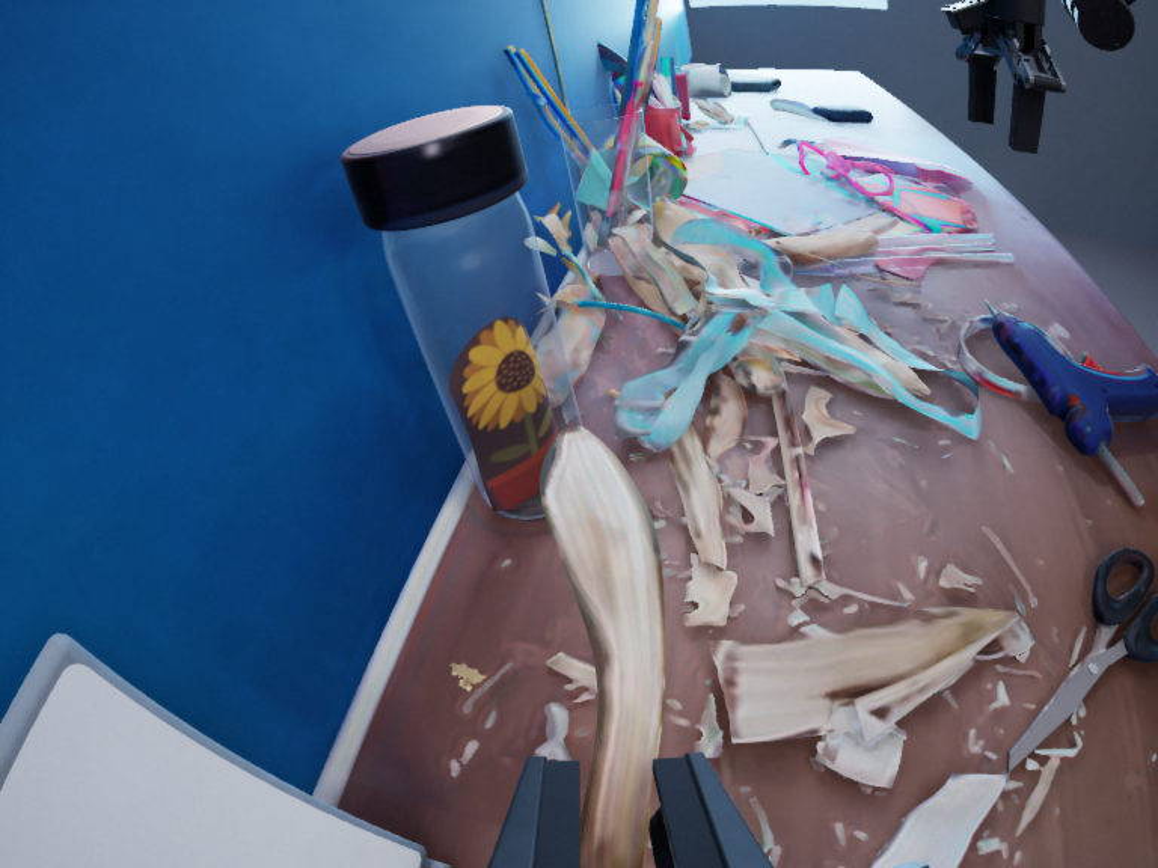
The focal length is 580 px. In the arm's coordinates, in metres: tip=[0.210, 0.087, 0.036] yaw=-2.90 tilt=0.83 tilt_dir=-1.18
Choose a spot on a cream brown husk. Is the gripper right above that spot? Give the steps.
Cream brown husk: at (882, 692)
Spot straight below the gripper: (639, 844)
Error right in the picture ≈ 0.095 m
Error up in the picture ≈ 0.042 m
Picture right, in the arm's axes = (cos(yaw), sin(yaw)) = (cos(-2.90), sin(-2.90)) = (-0.971, -0.239)
Picture up, in the arm's axes = (-sin(yaw), cos(yaw)) = (0.239, -0.971)
Move = error right * picture right + error up * picture up = 0.095 * (-0.971, -0.239) + 0.042 * (0.239, -0.971) = (-0.082, -0.063) m
New position = tip + move = (0.210, 0.087) + (-0.082, -0.063) = (0.128, 0.024) m
Length of the move = sqrt((-0.082)^2 + (-0.063)^2) = 0.103 m
Lined up (within 0.02 m)? 0.103 >= 0.02, so no
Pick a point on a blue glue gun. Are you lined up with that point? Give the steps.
Blue glue gun: at (1069, 389)
Spot straight below the gripper: (639, 844)
Error right in the picture ≈ 0.275 m
Error up in the picture ≈ 0.179 m
Picture right, in the arm's axes = (cos(yaw), sin(yaw)) = (cos(-2.90), sin(-2.90)) = (-0.971, -0.239)
Picture up, in the arm's axes = (-sin(yaw), cos(yaw)) = (0.239, -0.971)
Move = error right * picture right + error up * picture up = 0.275 * (-0.971, -0.239) + 0.179 * (0.239, -0.971) = (-0.224, -0.240) m
New position = tip + move = (0.210, 0.087) + (-0.224, -0.240) = (-0.014, -0.153) m
Length of the move = sqrt((-0.224)^2 + (-0.240)^2) = 0.328 m
Lined up (within 0.02 m)? 0.328 >= 0.02, so no
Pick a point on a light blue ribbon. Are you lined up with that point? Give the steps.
Light blue ribbon: at (646, 391)
Spot straight below the gripper: (639, 844)
Error right in the picture ≈ 0.019 m
Error up in the picture ≈ 0.221 m
Picture right, in the arm's axes = (cos(yaw), sin(yaw)) = (cos(-2.90), sin(-2.90)) = (-0.971, -0.239)
Picture up, in the arm's axes = (-sin(yaw), cos(yaw)) = (0.239, -0.971)
Move = error right * picture right + error up * picture up = 0.019 * (-0.971, -0.239) + 0.221 * (0.239, -0.971) = (0.034, -0.219) m
New position = tip + move = (0.210, 0.087) + (0.034, -0.219) = (0.244, -0.132) m
Length of the move = sqrt(0.034^2 + (-0.219)^2) = 0.222 m
Lined up (within 0.02 m)? 0.222 >= 0.02, so no
